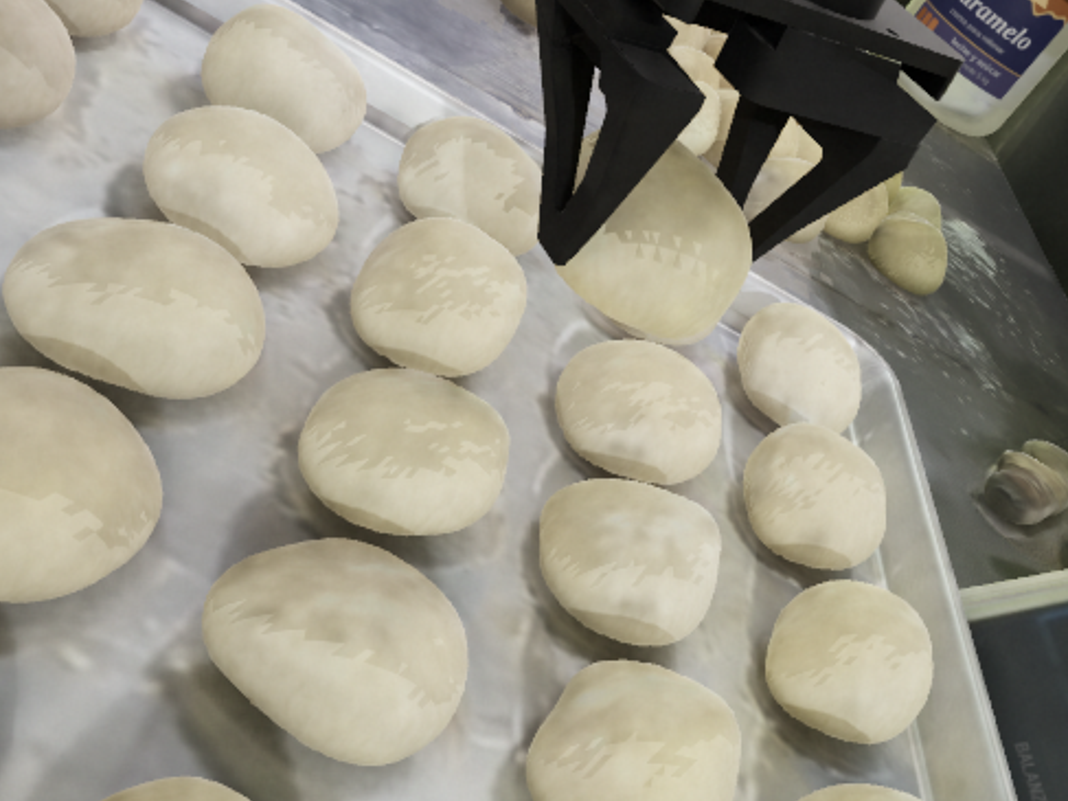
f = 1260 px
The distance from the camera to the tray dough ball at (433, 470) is 14.8 in.
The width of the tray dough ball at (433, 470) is 2.4 in.
